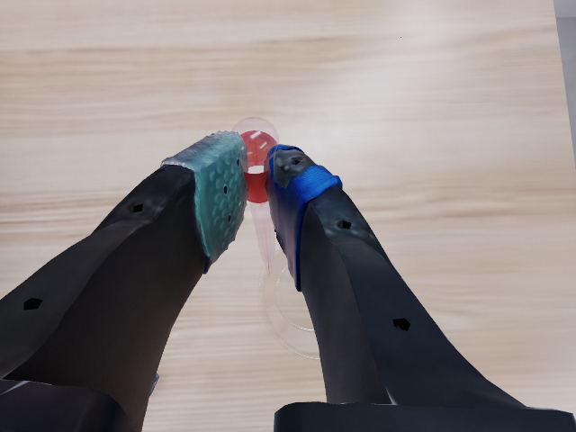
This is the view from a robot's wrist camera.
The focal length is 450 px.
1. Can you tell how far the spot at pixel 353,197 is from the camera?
Looking through the camera, the spot at pixel 353,197 is about 37.1cm away.
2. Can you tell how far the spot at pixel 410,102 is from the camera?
Looking through the camera, the spot at pixel 410,102 is about 38.2cm away.
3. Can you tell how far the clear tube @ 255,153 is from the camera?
Looking through the camera, the clear tube @ 255,153 is about 10.0cm away.
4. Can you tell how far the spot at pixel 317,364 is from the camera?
Looking through the camera, the spot at pixel 317,364 is about 35.2cm away.
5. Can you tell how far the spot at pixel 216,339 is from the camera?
Looking through the camera, the spot at pixel 216,339 is about 35.6cm away.
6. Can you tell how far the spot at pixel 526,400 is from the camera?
Looking through the camera, the spot at pixel 526,400 is about 34.6cm away.
